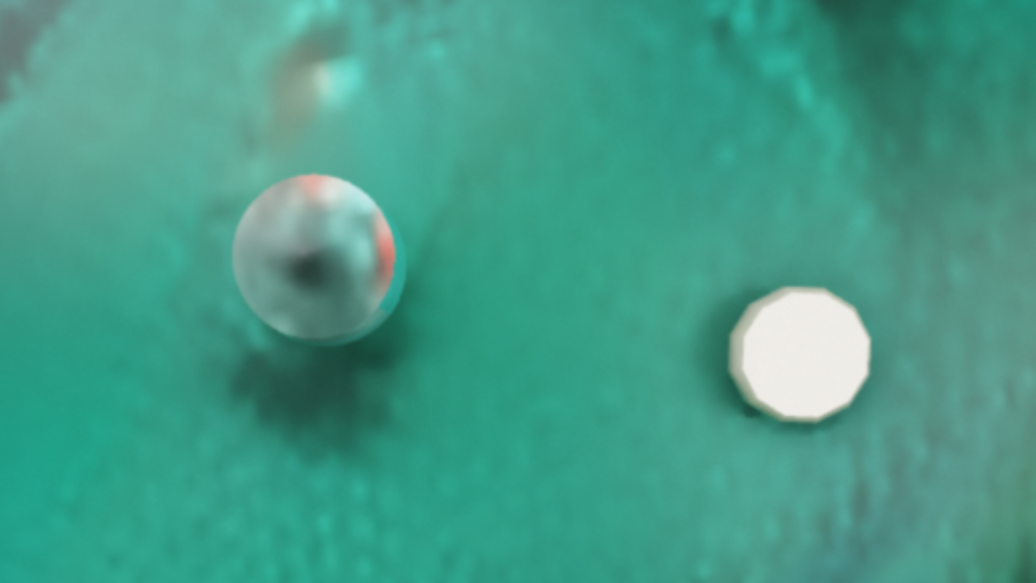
The distance between the camera and the white button at pixel (768, 363) comes out to 0.11 metres.
